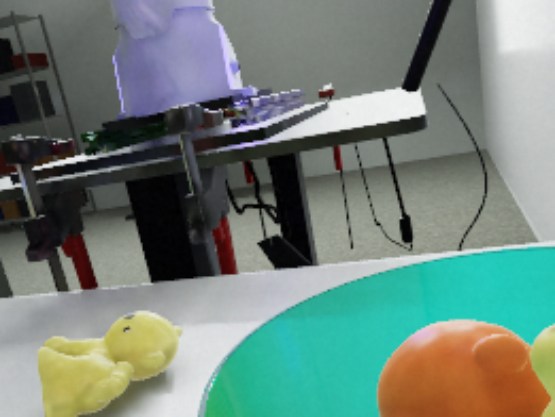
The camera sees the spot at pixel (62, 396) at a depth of twenty-nine centimetres.
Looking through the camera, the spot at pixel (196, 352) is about thirty-seven centimetres away.
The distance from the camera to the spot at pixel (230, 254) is sixty-two centimetres.
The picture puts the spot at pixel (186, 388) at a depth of thirty-two centimetres.
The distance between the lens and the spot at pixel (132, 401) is thirty-one centimetres.
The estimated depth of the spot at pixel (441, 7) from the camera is ninety-five centimetres.
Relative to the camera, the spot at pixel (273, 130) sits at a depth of sixty-two centimetres.
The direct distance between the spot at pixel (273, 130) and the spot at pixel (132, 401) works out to thirty-seven centimetres.
